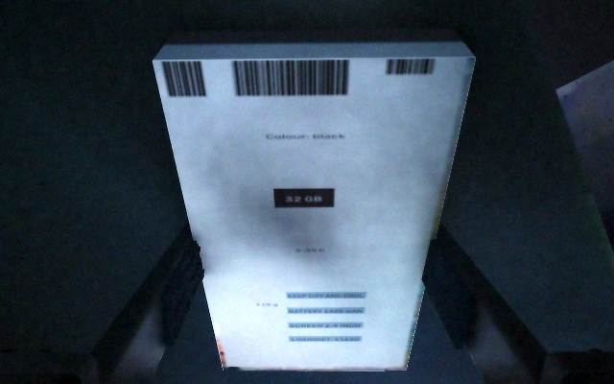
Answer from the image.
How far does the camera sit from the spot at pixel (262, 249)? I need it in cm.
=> 16cm
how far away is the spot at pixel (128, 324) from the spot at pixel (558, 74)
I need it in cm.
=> 53cm
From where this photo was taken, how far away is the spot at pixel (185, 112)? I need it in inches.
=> 5in
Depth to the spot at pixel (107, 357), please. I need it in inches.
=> 4in
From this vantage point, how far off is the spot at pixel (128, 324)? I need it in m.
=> 0.11m
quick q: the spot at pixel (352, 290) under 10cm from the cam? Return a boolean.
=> false
